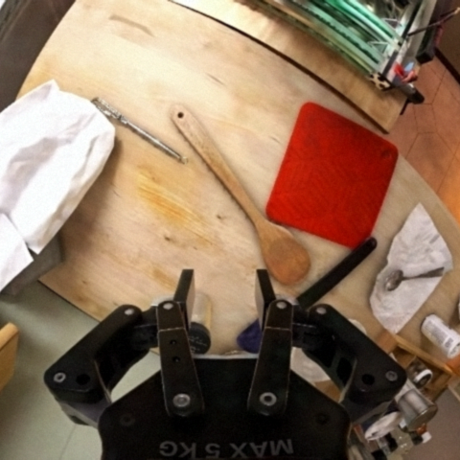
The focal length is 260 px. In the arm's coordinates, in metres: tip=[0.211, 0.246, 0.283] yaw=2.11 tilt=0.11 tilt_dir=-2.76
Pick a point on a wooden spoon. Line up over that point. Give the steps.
Wooden spoon: pixel (282, 256)
Going straight down, the gripper lands at: (220, 214)
Offset right in the image ≈ 0.095 m
Offset up in the image ≈ -0.064 m
Image right, in the arm's axes = (cos(yaw), sin(yaw)) = (cos(2.11), sin(2.11)) = (-0.513, 0.858)
Image up, in the arm's axes = (-sin(yaw), cos(yaw)) = (-0.858, -0.513)
Move = offset right × image right + offset up × image up = 0.095 × (-0.513, 0.858) + (-0.064) × (-0.858, -0.513) = (0.006, 0.114) m
Target = tip + move = (0.211, 0.246) + (0.006, 0.114) = (0.217, 0.360) m
Length of the move = √(0.006² + 0.114²) = 0.114 m
Lined up before moving (within 0.02 m)? 0.114 ≥ 0.02, so no
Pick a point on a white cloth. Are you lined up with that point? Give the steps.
White cloth: pixel (25, 157)
Going straight down, the gripper lands at: (220, 214)
Offset right in the image ≈ -0.235 m
Offset up in the image ≈ 0.098 m
Image right, in the arm's axes = (cos(yaw), sin(yaw)) = (cos(2.11), sin(2.11)) = (-0.513, 0.858)
Image up, in the arm's axes = (-sin(yaw), cos(yaw)) = (-0.858, -0.513)
Move = offset right × image right + offset up × image up = -0.235 × (-0.513, 0.858) + 0.098 × (-0.858, -0.513) = (0.036, -0.252) m
Target = tip + move = (0.211, 0.246) + (0.036, -0.252) = (0.247, -0.006) m
Length of the move = √(0.036² + (-0.252)²) = 0.255 m
Lined up (within 0.02 m)? 0.255 ≥ 0.02, so no
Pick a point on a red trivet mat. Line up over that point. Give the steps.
Red trivet mat: pixel (341, 208)
Going straight down, the gripper lands at: (220, 214)
Offset right in the image ≈ 0.187 m
Offset up in the image ≈ 0.011 m
Image right, in the arm's axes = (cos(yaw), sin(yaw)) = (cos(2.11), sin(2.11)) = (-0.513, 0.858)
Image up, in the arm's axes = (-sin(yaw), cos(yaw)) = (-0.858, -0.513)
Move = offset right × image right + offset up × image up = 0.187 × (-0.513, 0.858) + 0.011 × (-0.858, -0.513) = (-0.105, 0.155) m
Target = tip + move = (0.211, 0.246) + (-0.105, 0.155) = (0.106, 0.401) m
Length of the move = √((-0.105)² + 0.155²) = 0.187 m
Lined up before moving (within 0.02 m)? 0.187 ≥ 0.02, so no
